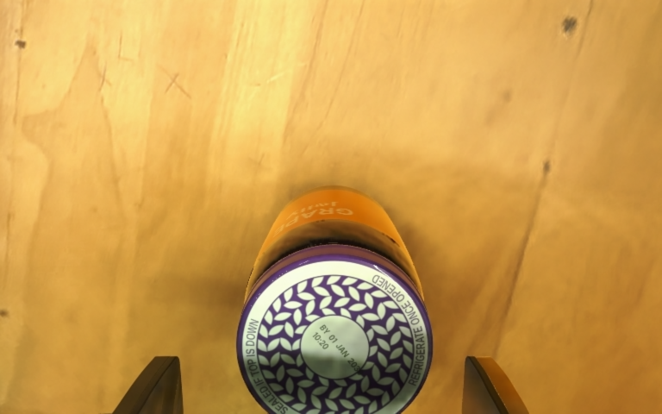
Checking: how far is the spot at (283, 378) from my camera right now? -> 16.5 cm
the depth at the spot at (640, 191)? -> 28.6 cm
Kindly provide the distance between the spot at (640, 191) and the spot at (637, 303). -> 7.0 cm
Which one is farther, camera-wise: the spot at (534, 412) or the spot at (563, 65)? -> the spot at (534, 412)
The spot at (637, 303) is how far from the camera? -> 29.9 cm
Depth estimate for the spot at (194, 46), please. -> 26.9 cm
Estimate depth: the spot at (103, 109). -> 27.6 cm
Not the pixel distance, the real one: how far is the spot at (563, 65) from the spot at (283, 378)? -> 22.6 cm
